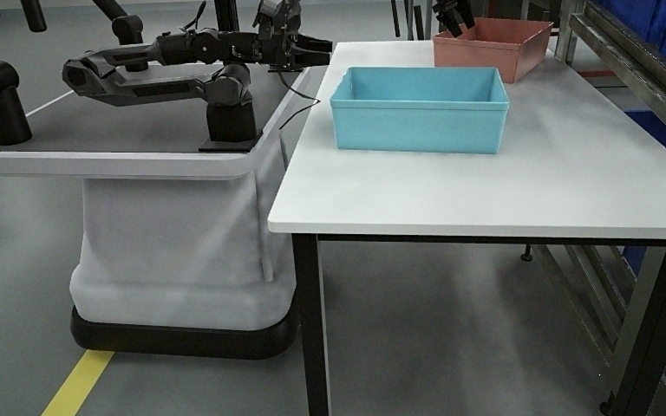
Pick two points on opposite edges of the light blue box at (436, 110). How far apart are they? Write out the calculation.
Physical size ≈ 31.1 cm
Endpoints: (331, 109), (507, 111)
Apparent size = √((507 − 331)² + (111 − 109)²) = 176 px
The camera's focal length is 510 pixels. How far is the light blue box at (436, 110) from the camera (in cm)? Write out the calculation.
Distance from the camera = focal length × physical size / apparent size = 510 × 31.1 / 176 = 90.1 cm
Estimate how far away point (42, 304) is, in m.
1.745
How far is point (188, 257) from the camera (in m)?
1.332
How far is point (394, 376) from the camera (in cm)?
141.0
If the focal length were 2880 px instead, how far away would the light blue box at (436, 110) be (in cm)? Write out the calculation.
Distance from the camera = focal length × physical size / apparent size = 2880 × 31.1 / 176 = 508.9 cm
